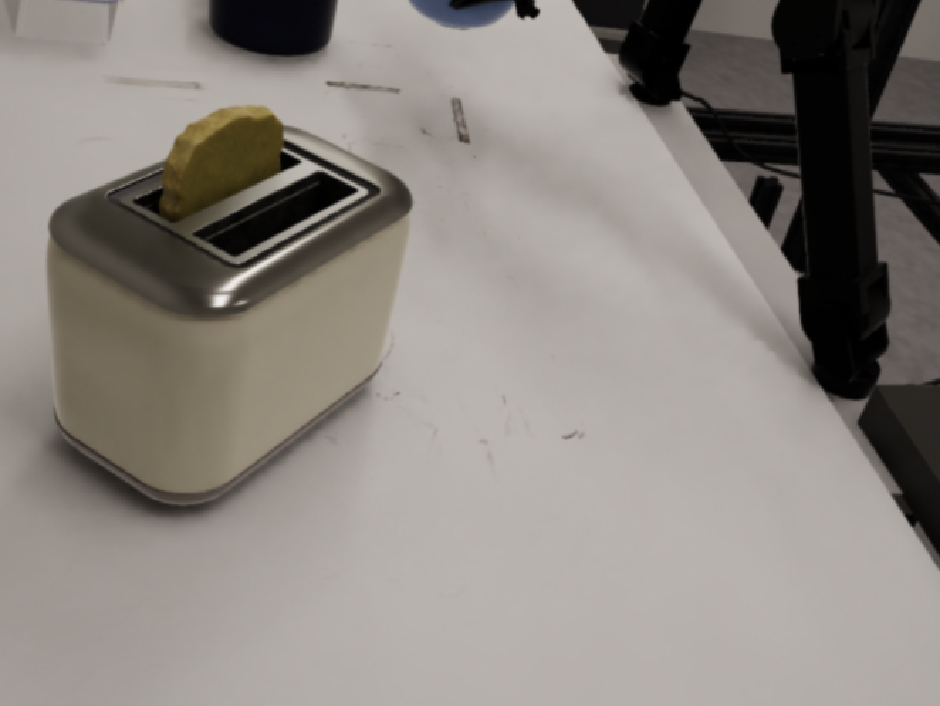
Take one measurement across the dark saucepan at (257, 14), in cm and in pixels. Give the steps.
Actual size: about 15.5 cm
Endpoints: (207, 7), (333, 25)
Apparent size = sqrt((333 - 207)^2 + (25 - 7)^2) = 127 px
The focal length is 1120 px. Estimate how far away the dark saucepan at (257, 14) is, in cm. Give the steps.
Distance from the camera = focal length * actual size / apparent size = 1120 * 15.5 / 127 = 136.7 cm
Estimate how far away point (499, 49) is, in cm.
155.8
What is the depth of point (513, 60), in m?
1.535
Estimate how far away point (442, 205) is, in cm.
117.6
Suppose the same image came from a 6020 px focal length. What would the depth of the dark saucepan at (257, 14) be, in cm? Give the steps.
Distance from the camera = focal length * actual size / apparent size = 6020 * 15.5 / 127 = 734.7 cm
